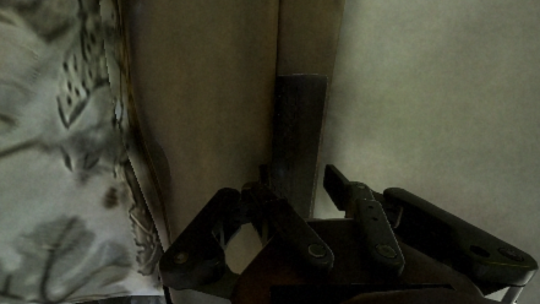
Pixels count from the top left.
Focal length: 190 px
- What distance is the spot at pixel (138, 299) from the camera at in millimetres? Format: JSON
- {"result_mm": 446}
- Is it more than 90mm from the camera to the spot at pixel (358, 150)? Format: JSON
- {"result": true}
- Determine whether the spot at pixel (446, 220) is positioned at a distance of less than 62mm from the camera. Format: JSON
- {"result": false}
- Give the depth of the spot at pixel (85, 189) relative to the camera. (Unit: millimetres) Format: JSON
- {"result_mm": 143}
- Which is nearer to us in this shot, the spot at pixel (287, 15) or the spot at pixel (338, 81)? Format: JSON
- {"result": "spot at pixel (287, 15)"}
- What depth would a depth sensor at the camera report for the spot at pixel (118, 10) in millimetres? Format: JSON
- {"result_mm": 156}
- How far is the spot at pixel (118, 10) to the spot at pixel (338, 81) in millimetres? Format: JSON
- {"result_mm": 213}
